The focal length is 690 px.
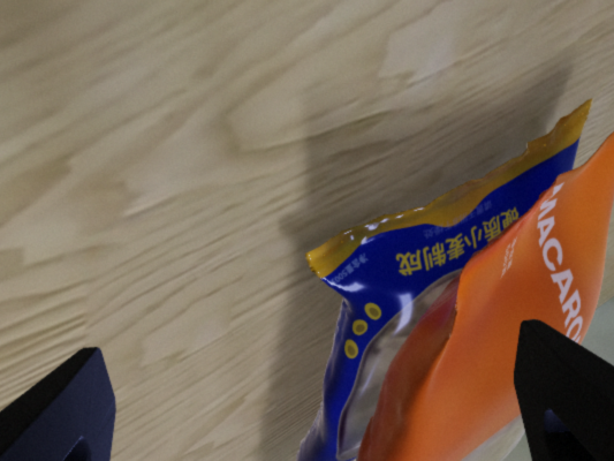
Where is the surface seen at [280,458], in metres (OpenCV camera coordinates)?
(-0.017, 0.150, 0.453)

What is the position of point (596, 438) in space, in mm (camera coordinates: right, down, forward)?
(36, 26, 87)

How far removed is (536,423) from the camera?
0.357 ft

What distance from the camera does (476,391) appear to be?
304 mm

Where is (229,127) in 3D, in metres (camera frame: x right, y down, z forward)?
(-0.027, -0.036, 0.241)

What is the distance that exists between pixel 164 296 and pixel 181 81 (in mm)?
97

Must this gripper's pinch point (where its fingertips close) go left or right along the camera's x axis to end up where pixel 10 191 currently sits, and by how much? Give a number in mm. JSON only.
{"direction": "left", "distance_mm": 88}

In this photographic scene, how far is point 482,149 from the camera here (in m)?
0.36

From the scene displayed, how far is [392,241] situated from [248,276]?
6.5 centimetres

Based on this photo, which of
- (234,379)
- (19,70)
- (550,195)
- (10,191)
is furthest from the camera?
(234,379)

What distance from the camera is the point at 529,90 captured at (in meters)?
0.35

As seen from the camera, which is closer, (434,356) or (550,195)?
(434,356)

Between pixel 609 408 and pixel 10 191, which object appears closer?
pixel 609 408

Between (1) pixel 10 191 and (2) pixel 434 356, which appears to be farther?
(2) pixel 434 356

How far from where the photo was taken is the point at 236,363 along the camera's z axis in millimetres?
343

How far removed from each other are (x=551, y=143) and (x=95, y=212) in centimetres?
22.9

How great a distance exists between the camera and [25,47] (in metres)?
0.18

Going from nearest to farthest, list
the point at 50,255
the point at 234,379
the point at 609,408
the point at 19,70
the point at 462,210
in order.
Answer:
the point at 609,408, the point at 19,70, the point at 50,255, the point at 462,210, the point at 234,379

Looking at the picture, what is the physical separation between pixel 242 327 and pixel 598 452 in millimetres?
249

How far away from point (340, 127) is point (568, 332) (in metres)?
0.16

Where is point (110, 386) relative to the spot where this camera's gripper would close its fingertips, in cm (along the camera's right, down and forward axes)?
(-3.5, 0.4, 0.0)

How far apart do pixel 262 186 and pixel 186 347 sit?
0.09 m

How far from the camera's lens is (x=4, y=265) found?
218 mm

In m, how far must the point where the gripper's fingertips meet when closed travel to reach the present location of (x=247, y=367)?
0.24

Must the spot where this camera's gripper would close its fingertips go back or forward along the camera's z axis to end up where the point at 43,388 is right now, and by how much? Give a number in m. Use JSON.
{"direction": "back", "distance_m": 0.021}

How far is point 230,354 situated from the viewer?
0.33 m

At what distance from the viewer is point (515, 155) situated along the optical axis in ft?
1.28
